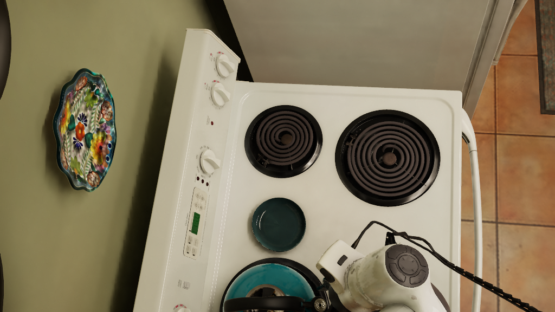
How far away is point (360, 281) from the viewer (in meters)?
0.98

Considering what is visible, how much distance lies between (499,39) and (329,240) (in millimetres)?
740

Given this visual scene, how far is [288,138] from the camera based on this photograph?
1508 millimetres

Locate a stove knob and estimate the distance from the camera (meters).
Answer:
[221, 63], 1.383 meters

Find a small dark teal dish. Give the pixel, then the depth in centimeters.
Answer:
[283, 220], 144.1 centimeters

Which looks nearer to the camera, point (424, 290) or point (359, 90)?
point (424, 290)

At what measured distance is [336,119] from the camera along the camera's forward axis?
1520 millimetres

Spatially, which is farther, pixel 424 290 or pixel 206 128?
pixel 206 128

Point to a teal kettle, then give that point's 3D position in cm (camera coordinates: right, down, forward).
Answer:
(269,273), at (-1.8, 24.7, 129.4)

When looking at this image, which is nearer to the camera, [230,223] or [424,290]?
[424,290]

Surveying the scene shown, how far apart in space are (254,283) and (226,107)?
407 mm

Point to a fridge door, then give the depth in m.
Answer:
[494,35], 1.640 m

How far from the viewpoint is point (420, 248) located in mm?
1380

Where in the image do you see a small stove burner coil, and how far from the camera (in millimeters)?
(288, 140), 1506 millimeters

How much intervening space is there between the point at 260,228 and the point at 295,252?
10.1cm

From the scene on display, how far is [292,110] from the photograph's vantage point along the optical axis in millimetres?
1538

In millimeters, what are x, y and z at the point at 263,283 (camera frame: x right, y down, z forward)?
(-30, 264, 1276)

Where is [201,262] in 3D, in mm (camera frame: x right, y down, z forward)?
(-160, 223, 1287)

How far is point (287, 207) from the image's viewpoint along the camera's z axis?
1450mm

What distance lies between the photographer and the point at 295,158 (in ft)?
4.97

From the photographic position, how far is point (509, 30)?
165.1cm

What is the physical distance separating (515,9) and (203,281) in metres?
1.03

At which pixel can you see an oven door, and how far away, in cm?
(466,124), 152.5 cm
